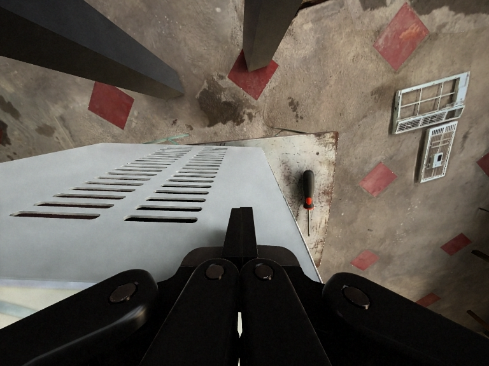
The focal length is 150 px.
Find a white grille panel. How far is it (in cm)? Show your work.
Position in the image: (433, 145)
Edge pixels: (428, 180), (441, 124)
Size in pixels = √((441 - 428)² + (180 - 124)²) = 57 px
True size ≈ 45.2 cm
Distance = focal length × true size / size in pixels = 150 × 45.2 / 57 = 118.9 cm
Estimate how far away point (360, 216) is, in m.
1.441
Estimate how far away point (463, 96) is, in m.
1.041
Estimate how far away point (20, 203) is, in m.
0.114
